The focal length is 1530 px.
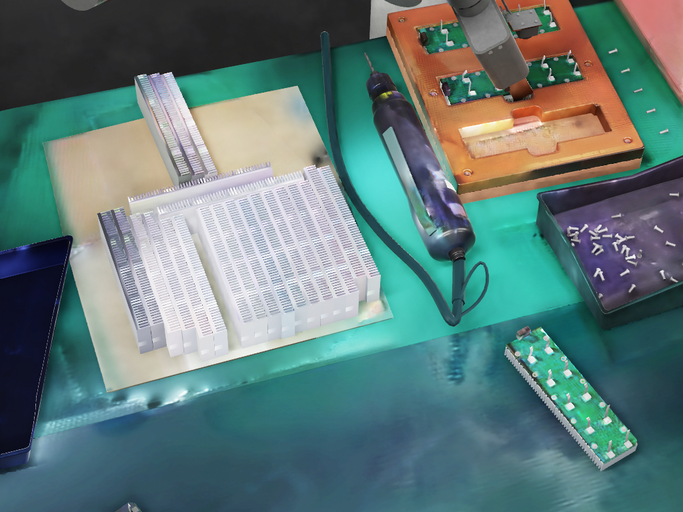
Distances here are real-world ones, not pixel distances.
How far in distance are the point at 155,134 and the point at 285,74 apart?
0.630ft

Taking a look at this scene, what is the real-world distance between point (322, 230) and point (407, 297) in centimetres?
11.7

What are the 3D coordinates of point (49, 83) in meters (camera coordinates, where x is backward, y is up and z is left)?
(-2.864, 0.324, 0.549)

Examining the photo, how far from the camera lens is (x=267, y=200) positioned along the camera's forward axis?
1.67m

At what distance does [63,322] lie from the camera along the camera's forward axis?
1.62m

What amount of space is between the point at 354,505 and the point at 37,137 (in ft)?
1.98

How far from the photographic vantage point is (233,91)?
1831 mm

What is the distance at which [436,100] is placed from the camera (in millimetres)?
1776

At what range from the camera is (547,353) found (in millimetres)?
1581

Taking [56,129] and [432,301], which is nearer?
[432,301]

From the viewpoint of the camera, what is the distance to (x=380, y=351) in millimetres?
1605

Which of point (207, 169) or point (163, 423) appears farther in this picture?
point (207, 169)

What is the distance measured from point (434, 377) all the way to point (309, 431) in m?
0.14

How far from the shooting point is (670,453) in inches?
60.49

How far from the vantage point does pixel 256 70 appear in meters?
1.85

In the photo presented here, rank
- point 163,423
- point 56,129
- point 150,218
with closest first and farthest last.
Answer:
1. point 163,423
2. point 150,218
3. point 56,129

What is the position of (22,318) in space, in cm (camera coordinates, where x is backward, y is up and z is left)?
(-162.0, -6.6, 33.9)
